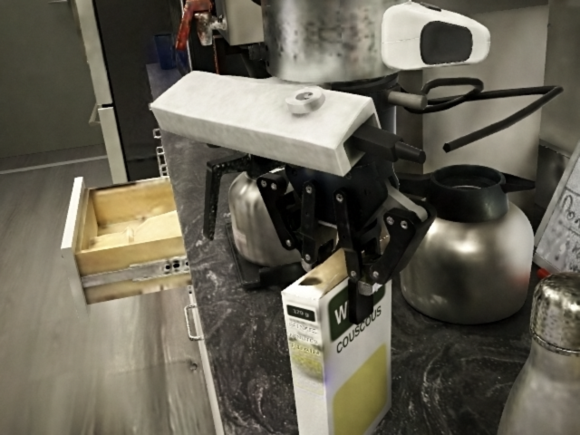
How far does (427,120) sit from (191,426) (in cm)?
136.4

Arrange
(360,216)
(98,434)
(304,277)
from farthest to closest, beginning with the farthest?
(98,434), (304,277), (360,216)

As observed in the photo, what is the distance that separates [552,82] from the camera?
0.992 metres

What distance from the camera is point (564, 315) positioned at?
13.04 inches

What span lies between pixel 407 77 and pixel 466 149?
13.4cm

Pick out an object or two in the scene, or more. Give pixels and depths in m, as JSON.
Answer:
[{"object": "silver coffee pot", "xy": [478, 242], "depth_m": 0.717}]

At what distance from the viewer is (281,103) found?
1.025ft

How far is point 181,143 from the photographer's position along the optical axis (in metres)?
1.533

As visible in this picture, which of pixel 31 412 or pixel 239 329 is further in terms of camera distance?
pixel 31 412

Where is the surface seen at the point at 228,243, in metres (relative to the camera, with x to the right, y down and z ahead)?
(-0.100, 0.042, 1.013)

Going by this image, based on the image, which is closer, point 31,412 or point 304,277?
point 304,277

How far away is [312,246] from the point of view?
44.3 cm

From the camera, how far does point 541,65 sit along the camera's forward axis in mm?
831

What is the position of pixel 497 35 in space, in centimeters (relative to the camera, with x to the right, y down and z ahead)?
(26.6, -23.4, 80.1)

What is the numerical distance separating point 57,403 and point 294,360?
1793mm

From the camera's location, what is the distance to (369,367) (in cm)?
49.2

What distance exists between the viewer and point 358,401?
488 millimetres

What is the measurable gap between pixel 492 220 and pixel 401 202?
0.384 metres
